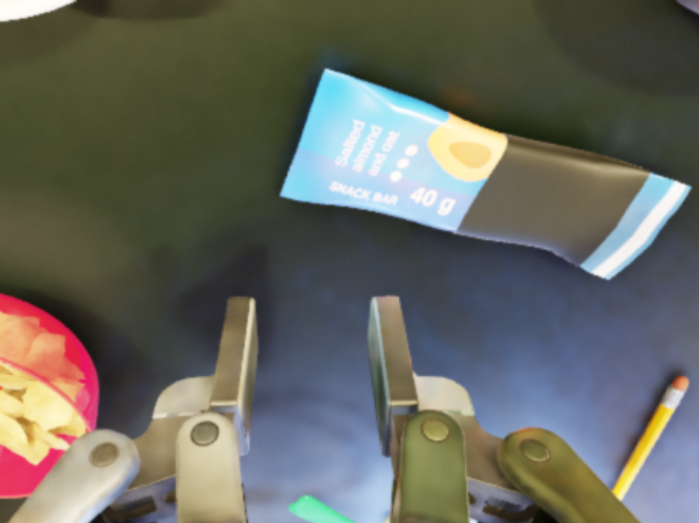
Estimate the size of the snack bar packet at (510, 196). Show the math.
True size ≈ 13.8 cm
Edge pixels: (303, 132), (652, 241)
Size in pixels = sqrt((652 - 303)^2 + (241 - 132)^2) = 366 px
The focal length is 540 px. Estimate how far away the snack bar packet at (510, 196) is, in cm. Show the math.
Depth = focal length * true size / size in pixels = 540 * 13.8 / 366 = 20.4 cm
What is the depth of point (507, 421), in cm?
31.9
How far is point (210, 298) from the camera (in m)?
0.25
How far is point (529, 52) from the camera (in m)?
0.18
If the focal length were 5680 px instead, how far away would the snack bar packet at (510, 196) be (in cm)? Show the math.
Depth = focal length * true size / size in pixels = 5680 * 13.8 / 366 = 214.2 cm
